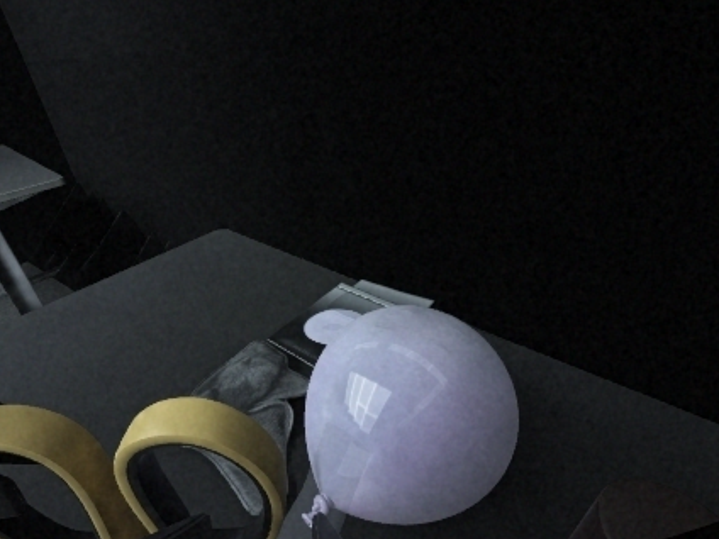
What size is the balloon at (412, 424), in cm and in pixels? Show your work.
Real size ≈ 15.5 cm
Endpoints: (412, 305), (412, 523)
Apparent size = 523 − 305 = 218 px
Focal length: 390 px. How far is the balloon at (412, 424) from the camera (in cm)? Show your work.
Depth = focal length × real size ÷ apparent size = 390 × 15.5 ÷ 218 = 27.7 cm
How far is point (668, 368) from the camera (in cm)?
69.2
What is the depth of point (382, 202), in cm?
96.8
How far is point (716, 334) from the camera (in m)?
0.623
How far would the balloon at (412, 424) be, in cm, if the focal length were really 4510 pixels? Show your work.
Depth = focal length × real size ÷ apparent size = 4510 × 15.5 ÷ 218 = 320.7 cm
